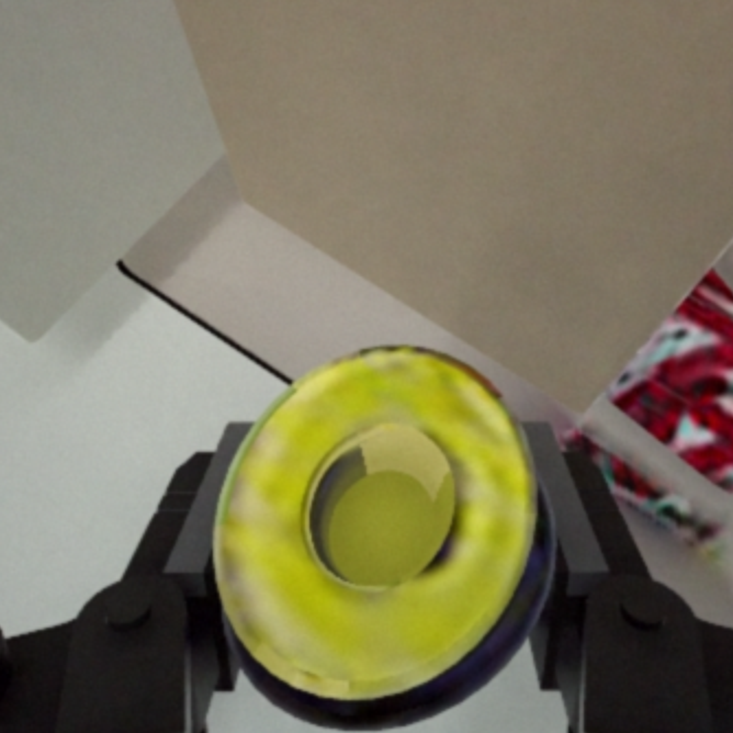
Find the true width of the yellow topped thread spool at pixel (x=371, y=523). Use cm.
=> 3.5 centimeters
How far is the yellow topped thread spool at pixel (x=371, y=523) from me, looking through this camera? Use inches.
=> 3.7 inches
